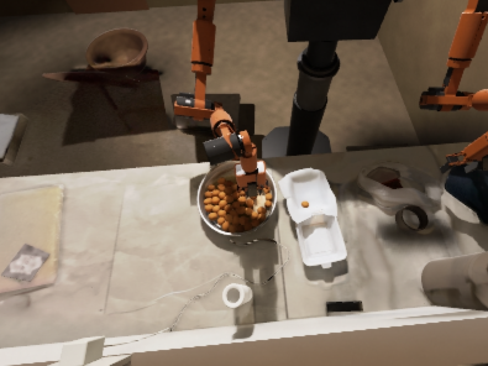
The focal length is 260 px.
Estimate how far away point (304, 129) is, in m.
1.26
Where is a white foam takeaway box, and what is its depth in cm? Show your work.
Position in the image: (328, 247)
Opposite edges: (300, 246), (342, 234)
Size in pixels = √((342 - 300)² + (246 - 234)²) = 44 px
Physical size ≈ 13.8 cm
Depth = focal length × physical size / size in pixels = 260 × 13.8 / 44 = 81.5 cm
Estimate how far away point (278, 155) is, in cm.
170.9
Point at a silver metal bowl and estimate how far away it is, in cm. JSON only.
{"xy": [214, 170], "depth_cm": 90.4}
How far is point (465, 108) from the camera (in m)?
0.82
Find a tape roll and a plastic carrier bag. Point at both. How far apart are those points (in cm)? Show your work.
Tape roll: pixel (419, 209), depth ≈ 85.1 cm
Plastic carrier bag: pixel (430, 192), depth ≈ 86.1 cm
Difference across the image ≈ 7.2 cm
Depth difference = 86.1 - 85.1 = 1.0 cm
Straight-line distance = √(difference across the image² + depth difference²) = √(7.2² + 1.0²) = 7.3 cm
